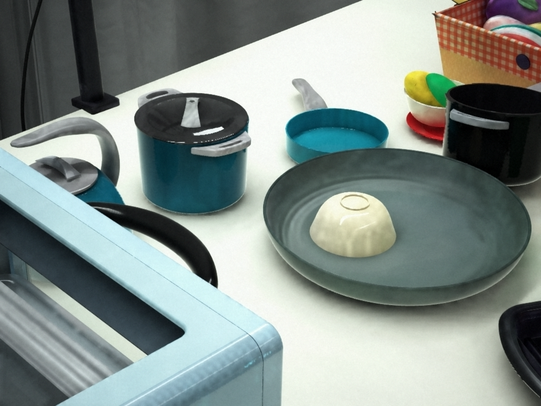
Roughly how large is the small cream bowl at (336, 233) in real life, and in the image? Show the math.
True span ≈ 7.6 cm
Opposite edges: (311, 224), (392, 224)
Span in the image = 392 - 311 = 81 px
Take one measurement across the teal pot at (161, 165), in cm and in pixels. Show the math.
True span ≈ 10.6 cm
Opposite edges: (140, 173), (247, 162)
Span in the image = √((247 - 140)² + (173 - 162)²) = 108 px
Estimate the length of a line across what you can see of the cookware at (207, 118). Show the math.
True span ≈ 11.2 cm
Opposite edges: (134, 118), (248, 118)
Span in the image = 248 - 134 = 114 px
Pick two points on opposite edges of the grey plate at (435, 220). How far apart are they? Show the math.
True span ≈ 24.8 cm
Opposite edges: (265, 226), (531, 226)
Span in the image = 531 - 265 = 266 px
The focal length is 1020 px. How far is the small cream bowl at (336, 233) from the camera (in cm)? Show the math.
Distance = focal length · true span / span in the image = 1020 · 7.6 / 81 = 95.7 cm
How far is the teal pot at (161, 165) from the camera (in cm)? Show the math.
Distance = focal length · true span / span in the image = 1020 · 10.6 / 108 = 100.1 cm
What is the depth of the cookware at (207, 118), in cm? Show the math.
Distance = focal length · true span / span in the image = 1020 · 11.2 / 114 = 100.2 cm
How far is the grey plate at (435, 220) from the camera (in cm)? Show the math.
Distance = focal length · true span / span in the image = 1020 · 24.8 / 266 = 95.1 cm
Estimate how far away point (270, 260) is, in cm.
94.7
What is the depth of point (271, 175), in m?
1.086
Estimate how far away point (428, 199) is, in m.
1.033
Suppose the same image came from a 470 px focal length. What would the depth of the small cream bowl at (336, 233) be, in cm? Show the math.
Distance = focal length · true span / span in the image = 470 · 7.6 / 81 = 44.1 cm
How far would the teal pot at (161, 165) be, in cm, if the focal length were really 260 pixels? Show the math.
Distance = focal length · true span / span in the image = 260 · 10.6 / 108 = 25.5 cm
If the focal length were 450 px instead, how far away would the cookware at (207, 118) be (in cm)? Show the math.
Distance = focal length · true span / span in the image = 450 · 11.2 / 114 = 44.2 cm
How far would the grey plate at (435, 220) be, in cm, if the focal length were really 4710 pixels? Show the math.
Distance = focal length · true span / span in the image = 4710 · 24.8 / 266 = 439.1 cm
